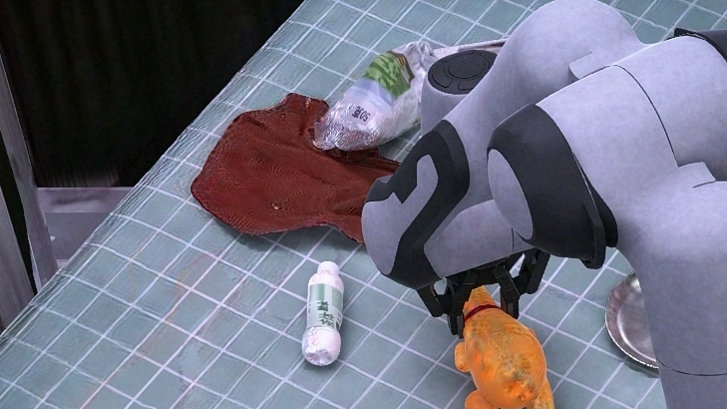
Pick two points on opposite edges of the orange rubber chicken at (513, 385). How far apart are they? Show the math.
True size ≈ 7.8 cm
Opposite edges: (466, 397), (546, 377)
Apparent size = sqrt((546 - 466)^2 + (397 - 377)^2) = 82 px
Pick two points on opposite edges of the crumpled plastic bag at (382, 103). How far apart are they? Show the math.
True size ≈ 7.7 cm
Opposite edges: (357, 80), (410, 129)
Apparent size = sqrt((410 - 357)^2 + (129 - 80)^2) = 72 px
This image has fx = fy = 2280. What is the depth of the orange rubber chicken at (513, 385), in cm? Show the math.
Depth = focal length * true size / apparent size = 2280 * 7.8 / 82 = 216.9 cm
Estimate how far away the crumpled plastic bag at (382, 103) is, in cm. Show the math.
Depth = focal length * true size / apparent size = 2280 * 7.7 / 72 = 243.8 cm
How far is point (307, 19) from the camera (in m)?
2.57
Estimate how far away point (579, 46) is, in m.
1.61
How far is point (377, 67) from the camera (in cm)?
240.9
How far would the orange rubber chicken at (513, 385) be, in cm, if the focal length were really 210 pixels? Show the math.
Depth = focal length * true size / apparent size = 210 * 7.8 / 82 = 20.0 cm
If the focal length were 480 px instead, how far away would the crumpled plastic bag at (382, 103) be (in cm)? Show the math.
Depth = focal length * true size / apparent size = 480 * 7.7 / 72 = 51.3 cm
